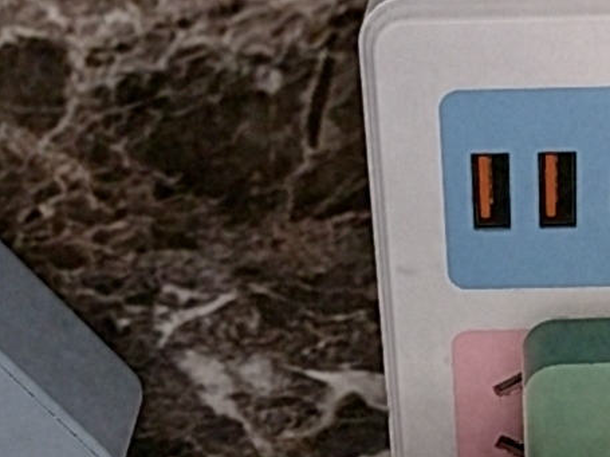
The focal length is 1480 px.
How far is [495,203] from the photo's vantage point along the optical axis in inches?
9.12

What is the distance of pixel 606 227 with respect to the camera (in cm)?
22.3

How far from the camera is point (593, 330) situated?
22.6 cm

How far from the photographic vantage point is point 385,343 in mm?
242

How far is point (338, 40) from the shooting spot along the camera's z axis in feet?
0.809

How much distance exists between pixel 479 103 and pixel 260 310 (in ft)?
0.250

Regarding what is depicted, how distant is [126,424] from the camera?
270 mm

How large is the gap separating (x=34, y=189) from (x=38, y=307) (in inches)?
0.81

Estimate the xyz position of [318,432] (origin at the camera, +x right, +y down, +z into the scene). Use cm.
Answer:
(0.3, 3.9, 28.8)

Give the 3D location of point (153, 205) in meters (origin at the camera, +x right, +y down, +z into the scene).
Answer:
(-0.026, -0.004, 0.267)

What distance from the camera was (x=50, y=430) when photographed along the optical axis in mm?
258

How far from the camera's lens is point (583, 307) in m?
0.230

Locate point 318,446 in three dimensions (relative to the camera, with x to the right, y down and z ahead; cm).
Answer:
(0.3, 4.2, 28.9)

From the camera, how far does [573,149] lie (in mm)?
217
